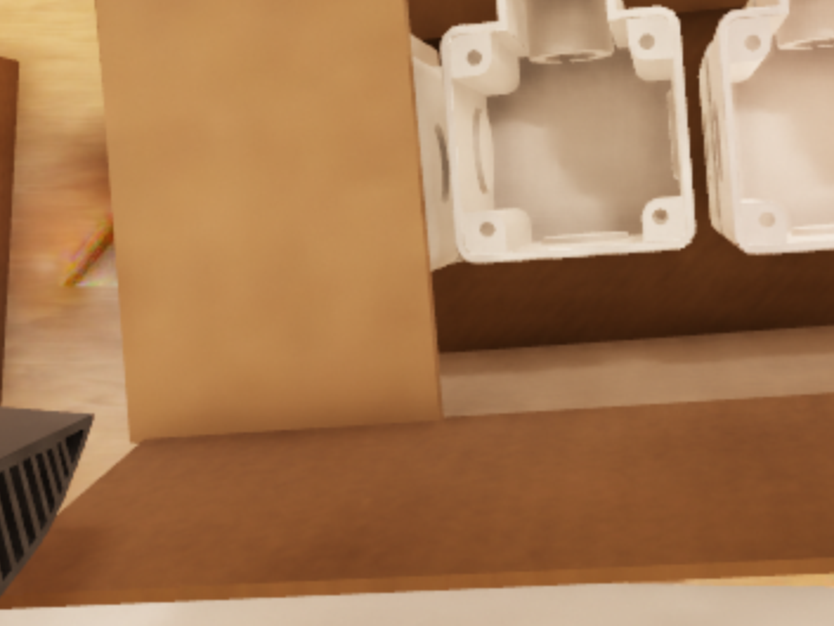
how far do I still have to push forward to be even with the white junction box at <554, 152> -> 142 millimeters
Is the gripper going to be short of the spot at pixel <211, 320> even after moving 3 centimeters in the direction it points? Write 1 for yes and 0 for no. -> 1
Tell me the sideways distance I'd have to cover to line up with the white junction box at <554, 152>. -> Right 68 millimeters
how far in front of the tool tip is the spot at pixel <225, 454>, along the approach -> 62 millimeters
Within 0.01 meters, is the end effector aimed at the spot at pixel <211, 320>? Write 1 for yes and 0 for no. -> 0
